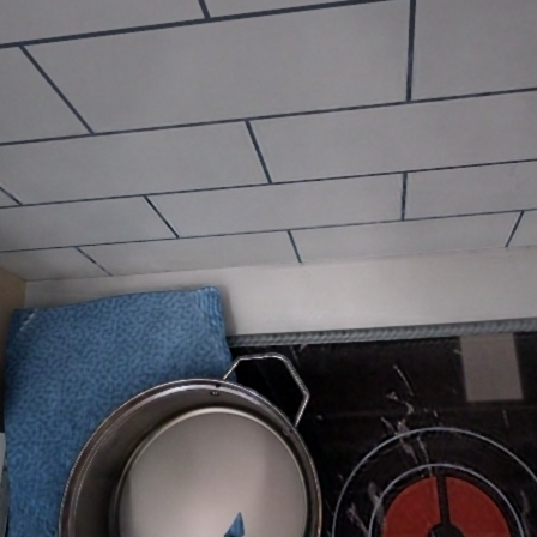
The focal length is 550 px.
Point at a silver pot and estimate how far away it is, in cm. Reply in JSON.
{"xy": [212, 448], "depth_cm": 23.7}
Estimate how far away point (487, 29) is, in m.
0.139
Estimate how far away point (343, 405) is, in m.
0.242
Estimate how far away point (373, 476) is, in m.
0.230
